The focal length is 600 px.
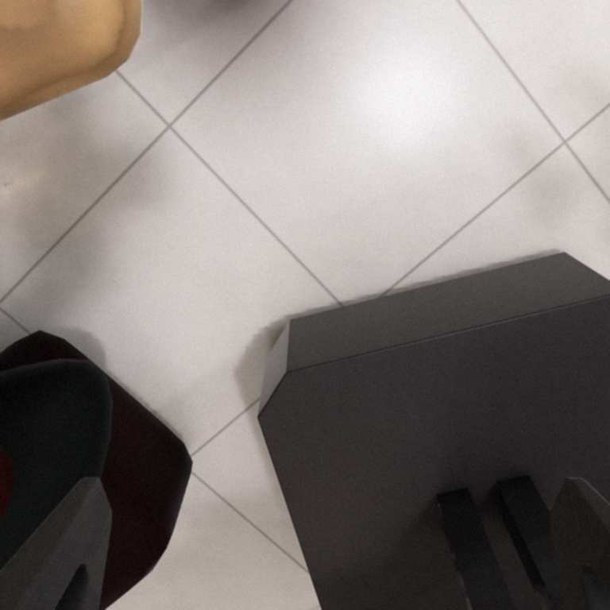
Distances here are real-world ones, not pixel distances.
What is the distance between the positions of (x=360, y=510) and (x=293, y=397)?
8.87 inches

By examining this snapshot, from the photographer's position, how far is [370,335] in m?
0.91

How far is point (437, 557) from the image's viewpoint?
38.49 inches

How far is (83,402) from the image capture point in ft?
2.82

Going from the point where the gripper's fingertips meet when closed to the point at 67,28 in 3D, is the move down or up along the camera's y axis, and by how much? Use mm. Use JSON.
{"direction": "up", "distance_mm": 111}

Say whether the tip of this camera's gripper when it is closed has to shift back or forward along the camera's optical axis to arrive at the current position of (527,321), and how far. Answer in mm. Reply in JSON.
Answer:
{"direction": "forward", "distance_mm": 717}

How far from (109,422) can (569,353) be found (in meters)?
0.68

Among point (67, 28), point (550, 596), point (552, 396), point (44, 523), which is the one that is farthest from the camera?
point (552, 396)

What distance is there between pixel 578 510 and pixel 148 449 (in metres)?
1.00

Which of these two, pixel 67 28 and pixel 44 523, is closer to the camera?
pixel 44 523

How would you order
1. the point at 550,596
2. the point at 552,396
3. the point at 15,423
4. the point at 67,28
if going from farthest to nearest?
the point at 552,396
the point at 15,423
the point at 550,596
the point at 67,28

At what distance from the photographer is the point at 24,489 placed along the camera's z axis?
2.593 feet

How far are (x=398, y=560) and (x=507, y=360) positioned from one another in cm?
38.4

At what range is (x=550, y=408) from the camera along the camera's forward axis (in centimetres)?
88.3

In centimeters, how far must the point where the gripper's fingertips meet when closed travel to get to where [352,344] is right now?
77.8

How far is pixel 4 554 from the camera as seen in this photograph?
2.502ft

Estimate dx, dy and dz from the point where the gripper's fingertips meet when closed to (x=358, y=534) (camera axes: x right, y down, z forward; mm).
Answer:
(81, 329, 842)

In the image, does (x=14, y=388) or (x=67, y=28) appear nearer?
(x=67, y=28)

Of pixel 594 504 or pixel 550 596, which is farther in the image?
pixel 550 596

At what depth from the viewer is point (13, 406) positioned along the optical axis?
81.5 centimetres

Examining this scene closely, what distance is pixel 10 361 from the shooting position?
0.94m

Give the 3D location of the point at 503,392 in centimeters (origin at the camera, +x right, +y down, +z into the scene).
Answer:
(29.0, 12.8, 87.5)

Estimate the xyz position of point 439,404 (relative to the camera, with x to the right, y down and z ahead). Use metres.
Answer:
(0.198, 0.146, 0.882)

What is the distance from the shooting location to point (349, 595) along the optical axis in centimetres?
100.5

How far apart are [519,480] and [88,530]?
0.91 m

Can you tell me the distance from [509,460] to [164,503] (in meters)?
0.55

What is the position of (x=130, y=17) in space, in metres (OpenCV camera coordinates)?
(-0.049, -0.081, 0.168)
